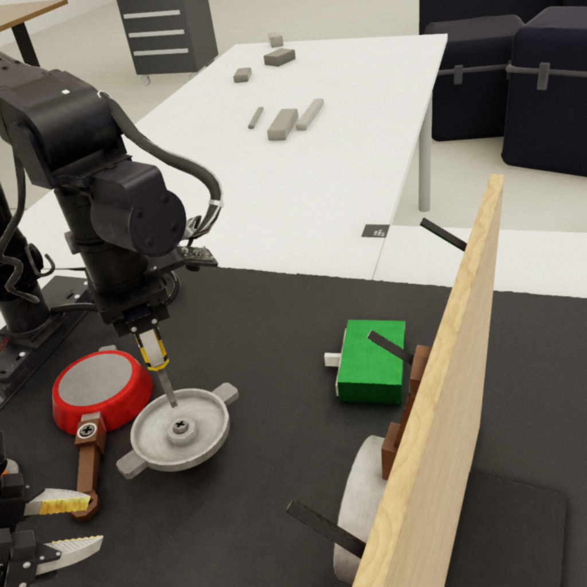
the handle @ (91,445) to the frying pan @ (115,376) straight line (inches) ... 4.3
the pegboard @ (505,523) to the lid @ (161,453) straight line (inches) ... 14.9
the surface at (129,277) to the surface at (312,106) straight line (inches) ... 49.0
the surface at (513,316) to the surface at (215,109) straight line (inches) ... 49.8
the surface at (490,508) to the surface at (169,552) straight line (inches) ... 13.3
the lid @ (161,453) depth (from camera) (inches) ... 26.8
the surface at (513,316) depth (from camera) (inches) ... 33.9
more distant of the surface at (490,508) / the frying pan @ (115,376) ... frying pan @ (115,376)
